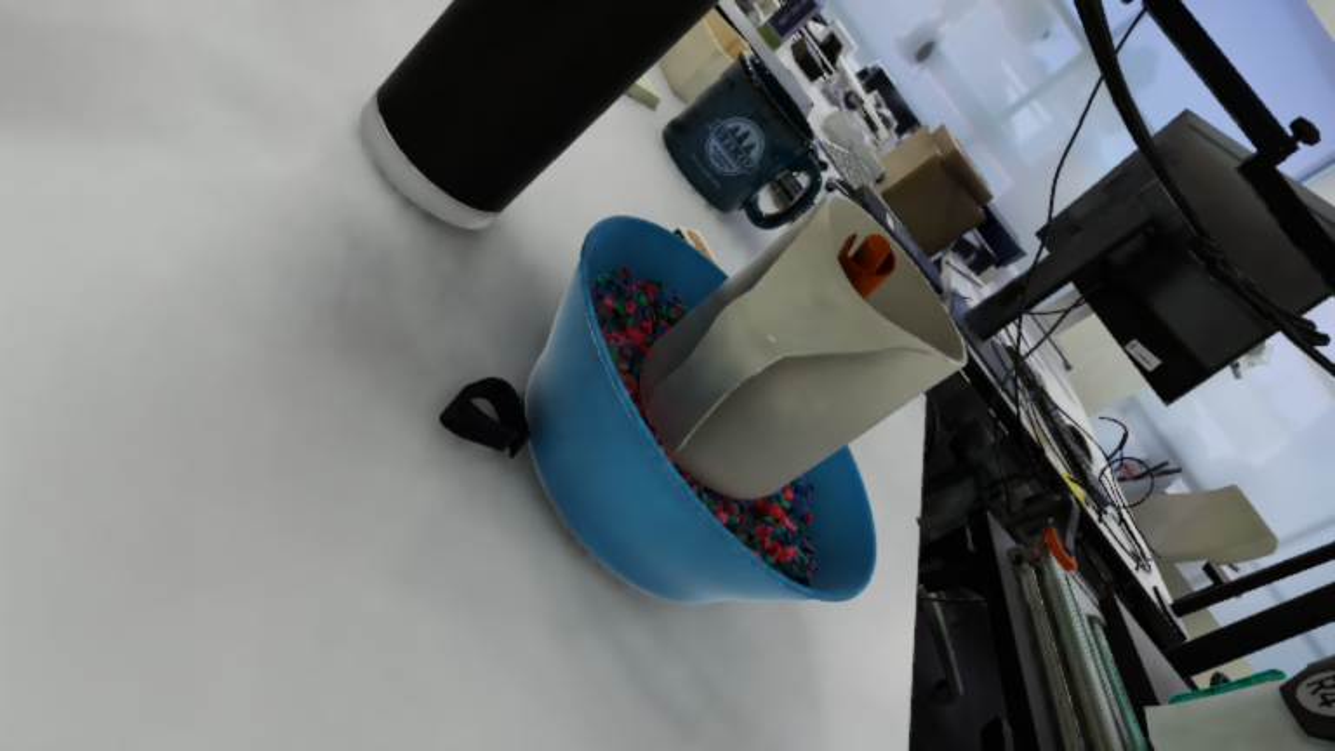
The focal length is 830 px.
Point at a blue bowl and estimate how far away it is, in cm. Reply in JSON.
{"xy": [571, 442], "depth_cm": 28.5}
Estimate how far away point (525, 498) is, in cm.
30.1
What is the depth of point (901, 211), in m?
1.645
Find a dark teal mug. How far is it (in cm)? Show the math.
Pixel: (725, 117)
Edge pixels: (698, 95), (808, 205)
Apparent size = √((808 - 698)² + (205 - 95)²) = 156 px
Actual size ≈ 13.0 cm
Depth = focal length · actual size / apparent size = 830 · 13.0 / 156 = 69.2 cm
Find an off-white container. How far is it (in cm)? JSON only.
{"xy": [814, 379], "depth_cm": 28.3}
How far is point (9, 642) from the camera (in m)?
0.160
